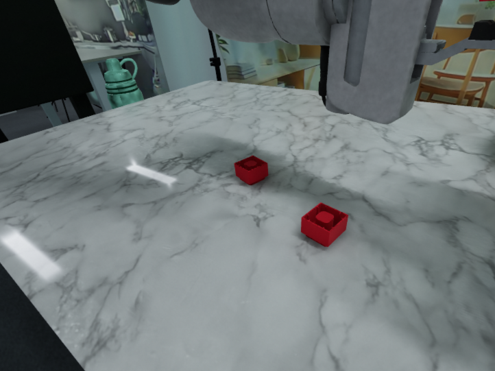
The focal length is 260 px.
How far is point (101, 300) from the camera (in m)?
0.213
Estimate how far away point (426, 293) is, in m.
0.201
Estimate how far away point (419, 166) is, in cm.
34.9
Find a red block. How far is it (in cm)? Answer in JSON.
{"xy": [254, 170], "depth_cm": 32.4}
